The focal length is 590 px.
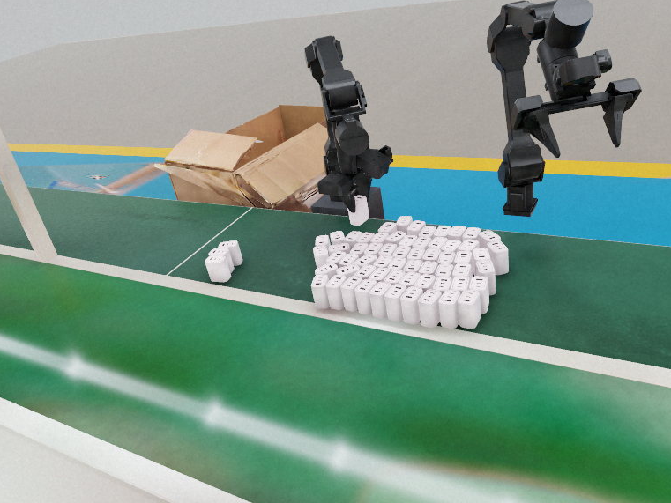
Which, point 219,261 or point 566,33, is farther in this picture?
point 219,261

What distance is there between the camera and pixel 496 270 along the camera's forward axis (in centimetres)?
114.5

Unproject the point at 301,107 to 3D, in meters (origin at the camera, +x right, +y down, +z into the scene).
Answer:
(-0.125, -0.521, 2.141)

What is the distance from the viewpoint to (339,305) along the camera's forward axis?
3.707 feet

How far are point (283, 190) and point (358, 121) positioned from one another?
0.550 metres

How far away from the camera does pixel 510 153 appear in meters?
1.259

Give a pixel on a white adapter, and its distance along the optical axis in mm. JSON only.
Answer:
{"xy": [406, 303], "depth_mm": 1040}

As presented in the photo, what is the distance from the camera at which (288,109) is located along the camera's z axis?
2.182m

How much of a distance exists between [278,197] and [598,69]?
0.946m

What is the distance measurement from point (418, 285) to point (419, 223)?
24.3 cm

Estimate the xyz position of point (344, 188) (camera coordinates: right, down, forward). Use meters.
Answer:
(0.017, -0.127, 1.182)

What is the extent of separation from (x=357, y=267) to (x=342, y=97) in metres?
0.332

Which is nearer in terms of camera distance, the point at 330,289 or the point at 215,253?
the point at 330,289

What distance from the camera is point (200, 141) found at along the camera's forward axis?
184.2 cm

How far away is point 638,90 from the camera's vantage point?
0.913 metres

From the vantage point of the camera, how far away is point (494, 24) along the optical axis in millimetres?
1210

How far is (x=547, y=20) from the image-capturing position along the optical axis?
3.116 feet

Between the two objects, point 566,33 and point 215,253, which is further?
point 215,253
